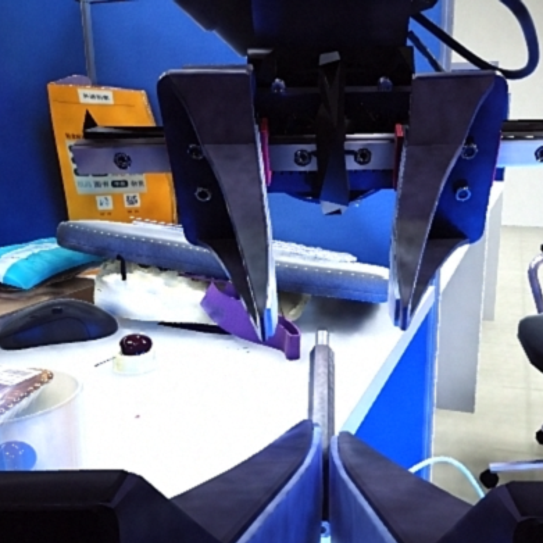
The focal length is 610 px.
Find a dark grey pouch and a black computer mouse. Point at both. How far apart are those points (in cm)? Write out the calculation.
Dark grey pouch: pixel (136, 245), depth ≈ 70.9 cm
Black computer mouse: pixel (36, 331), depth ≈ 65.7 cm
Difference in the image plane ≈ 13.2 cm
Depth difference = 70.9 − 65.7 = 5.2 cm
Distance = √(difference in the image plane² + depth difference²) = √(13.2² + 5.2²) = 14.2 cm
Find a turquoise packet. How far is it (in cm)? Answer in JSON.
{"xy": [22, 274], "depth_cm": 75.5}
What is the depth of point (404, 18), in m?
0.194
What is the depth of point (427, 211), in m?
0.157
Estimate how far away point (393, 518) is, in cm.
6.4
